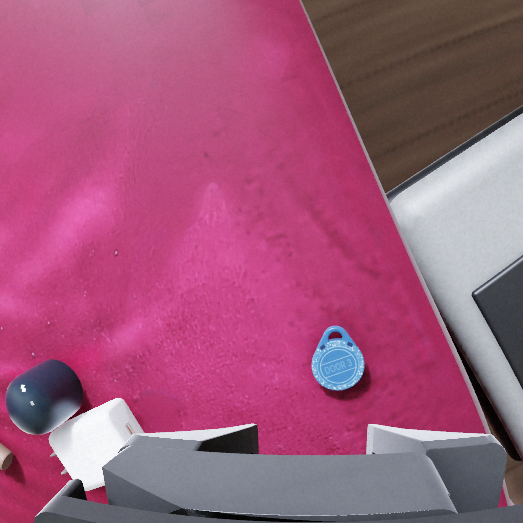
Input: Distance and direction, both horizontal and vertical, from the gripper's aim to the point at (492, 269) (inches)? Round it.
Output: right by 8 and up by 2
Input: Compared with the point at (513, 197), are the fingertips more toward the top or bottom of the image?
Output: bottom
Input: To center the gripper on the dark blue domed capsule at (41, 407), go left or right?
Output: left
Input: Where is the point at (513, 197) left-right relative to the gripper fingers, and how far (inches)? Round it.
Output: right by 9
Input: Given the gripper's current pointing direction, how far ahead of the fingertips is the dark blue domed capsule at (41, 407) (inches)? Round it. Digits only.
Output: 1
